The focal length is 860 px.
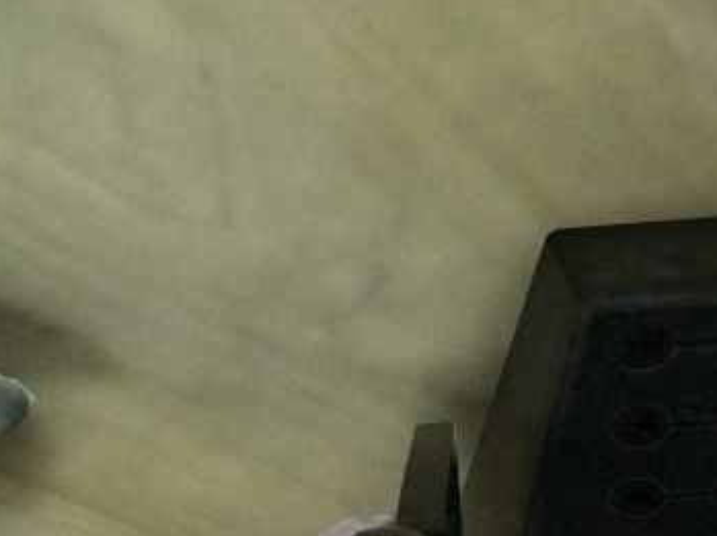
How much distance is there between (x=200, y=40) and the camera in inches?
4.21

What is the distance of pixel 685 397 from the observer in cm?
12.5

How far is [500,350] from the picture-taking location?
0.148 metres

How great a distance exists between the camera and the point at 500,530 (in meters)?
0.160

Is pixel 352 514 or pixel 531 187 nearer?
pixel 531 187

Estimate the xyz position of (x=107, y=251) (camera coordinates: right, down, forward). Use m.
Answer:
(-0.038, -0.003, 0.136)

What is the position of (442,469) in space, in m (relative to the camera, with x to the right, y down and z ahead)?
(0.013, 0.030, 0.130)

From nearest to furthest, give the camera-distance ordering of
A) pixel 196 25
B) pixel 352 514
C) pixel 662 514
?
pixel 196 25 → pixel 662 514 → pixel 352 514

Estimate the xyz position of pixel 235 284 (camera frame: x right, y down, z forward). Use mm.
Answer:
(-19, 2, 140)

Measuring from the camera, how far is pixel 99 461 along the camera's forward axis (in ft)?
0.593

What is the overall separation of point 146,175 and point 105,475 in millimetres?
85

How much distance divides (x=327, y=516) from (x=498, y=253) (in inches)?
3.48

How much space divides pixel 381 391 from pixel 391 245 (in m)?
0.038

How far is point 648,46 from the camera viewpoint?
0.335ft

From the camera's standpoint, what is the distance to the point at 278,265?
13.6 centimetres

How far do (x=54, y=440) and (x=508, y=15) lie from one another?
0.125 metres

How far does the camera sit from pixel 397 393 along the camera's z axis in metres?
0.158

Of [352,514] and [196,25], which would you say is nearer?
[196,25]

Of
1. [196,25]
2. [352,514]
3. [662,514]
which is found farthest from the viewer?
[352,514]

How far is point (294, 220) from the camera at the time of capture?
0.128 meters

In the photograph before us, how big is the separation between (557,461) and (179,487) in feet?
0.284
